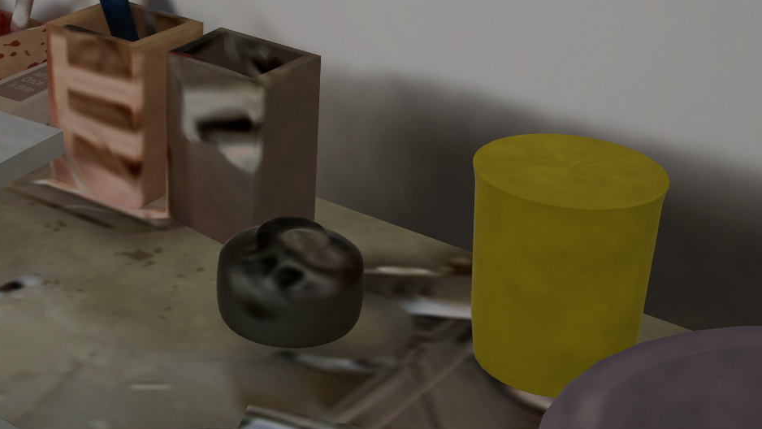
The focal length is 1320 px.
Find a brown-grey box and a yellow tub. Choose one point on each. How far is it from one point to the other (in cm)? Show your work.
Brown-grey box: pixel (268, 130), depth: about 87.6 cm
Yellow tub: pixel (569, 201), depth: about 69.9 cm
Difference across the image: about 15.9 cm
Depth difference = 87.6 - 69.9 = 17.7 cm
Straight-line distance = sqrt(difference across the image^2 + depth difference^2) = sqrt(15.9^2 + 17.7^2) = 23.8 cm
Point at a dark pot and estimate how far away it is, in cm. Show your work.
Pixel: (281, 282)
Opposite edges: (216, 282), (364, 282)
Apparent size = 364 - 216 = 148 px
True size: about 9.0 cm
Depth = focal length * true size / apparent size = 1320 * 9.0 / 148 = 80.3 cm
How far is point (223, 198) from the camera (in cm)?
90.0
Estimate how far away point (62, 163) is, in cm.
100.0
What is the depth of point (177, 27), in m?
0.970
